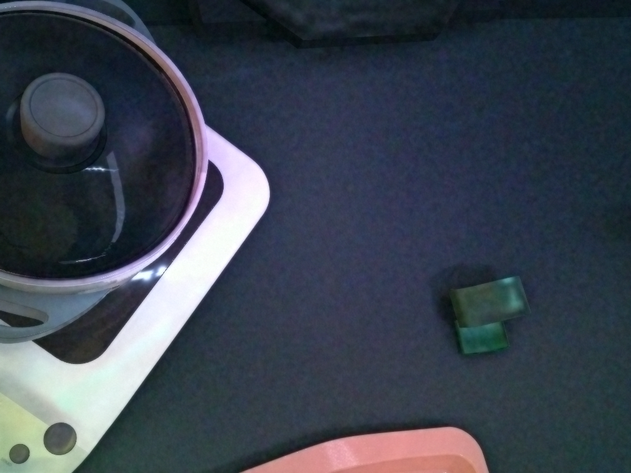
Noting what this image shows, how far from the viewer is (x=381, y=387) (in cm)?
44.1

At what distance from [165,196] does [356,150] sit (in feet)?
0.55

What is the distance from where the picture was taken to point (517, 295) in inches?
17.94

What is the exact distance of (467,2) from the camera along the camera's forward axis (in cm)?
50.8

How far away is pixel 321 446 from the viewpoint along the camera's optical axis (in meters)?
0.41

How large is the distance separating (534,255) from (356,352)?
0.422 ft

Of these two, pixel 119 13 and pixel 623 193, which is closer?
pixel 119 13

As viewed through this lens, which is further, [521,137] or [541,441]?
[521,137]

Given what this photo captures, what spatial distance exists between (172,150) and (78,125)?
4.5cm

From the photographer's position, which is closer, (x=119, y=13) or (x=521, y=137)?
(x=119, y=13)

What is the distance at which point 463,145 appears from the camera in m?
0.51

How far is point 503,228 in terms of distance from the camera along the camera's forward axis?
1.637 ft

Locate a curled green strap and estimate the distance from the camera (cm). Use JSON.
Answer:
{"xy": [485, 317], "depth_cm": 44.6}

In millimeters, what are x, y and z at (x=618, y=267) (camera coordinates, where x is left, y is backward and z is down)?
(-180, -519, 18)

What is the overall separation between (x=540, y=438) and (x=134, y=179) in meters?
0.26

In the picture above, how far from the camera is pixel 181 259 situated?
1.286 ft

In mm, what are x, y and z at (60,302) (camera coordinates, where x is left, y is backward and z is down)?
(93, -321, 24)

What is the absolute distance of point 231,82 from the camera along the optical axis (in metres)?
0.47

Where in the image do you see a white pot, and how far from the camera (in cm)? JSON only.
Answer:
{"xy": [32, 294], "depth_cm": 31.8}
